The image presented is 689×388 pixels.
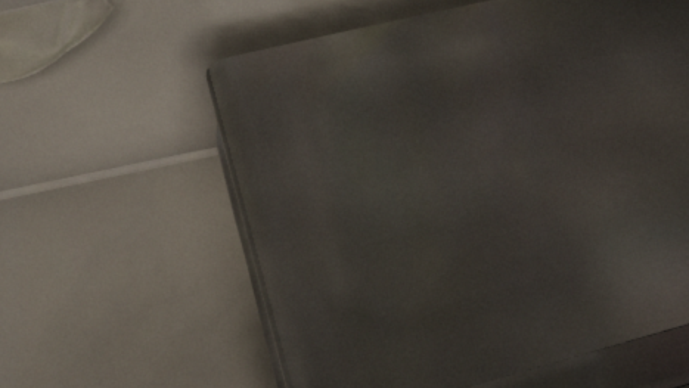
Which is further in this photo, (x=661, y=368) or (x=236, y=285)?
(x=236, y=285)

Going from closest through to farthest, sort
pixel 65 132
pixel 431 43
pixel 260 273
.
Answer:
pixel 260 273 → pixel 431 43 → pixel 65 132

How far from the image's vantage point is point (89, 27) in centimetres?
60.4

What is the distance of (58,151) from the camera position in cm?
78.6

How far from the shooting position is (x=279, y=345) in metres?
0.404

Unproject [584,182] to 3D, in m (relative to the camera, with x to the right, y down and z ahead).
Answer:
(0.128, -0.006, 0.453)

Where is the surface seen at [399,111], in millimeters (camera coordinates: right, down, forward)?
(31, -48, 493)

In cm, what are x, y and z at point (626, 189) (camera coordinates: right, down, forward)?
(14.8, -0.2, 44.8)

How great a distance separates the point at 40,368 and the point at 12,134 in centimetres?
21.1

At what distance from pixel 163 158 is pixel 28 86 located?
14.7 cm

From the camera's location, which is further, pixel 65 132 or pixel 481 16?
pixel 65 132

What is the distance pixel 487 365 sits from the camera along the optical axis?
15.17 inches

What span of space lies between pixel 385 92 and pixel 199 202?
336 mm

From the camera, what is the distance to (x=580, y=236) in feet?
1.410

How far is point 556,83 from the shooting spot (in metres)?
0.503

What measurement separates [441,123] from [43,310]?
0.415 metres

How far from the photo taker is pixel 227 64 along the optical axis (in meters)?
0.526

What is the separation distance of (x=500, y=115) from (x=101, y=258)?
418 mm

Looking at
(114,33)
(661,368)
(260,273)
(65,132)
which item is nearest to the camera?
(661,368)

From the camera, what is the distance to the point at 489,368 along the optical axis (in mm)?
384

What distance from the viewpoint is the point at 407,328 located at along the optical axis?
1.311 ft

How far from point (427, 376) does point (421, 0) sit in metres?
0.452

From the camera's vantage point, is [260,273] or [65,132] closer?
[260,273]
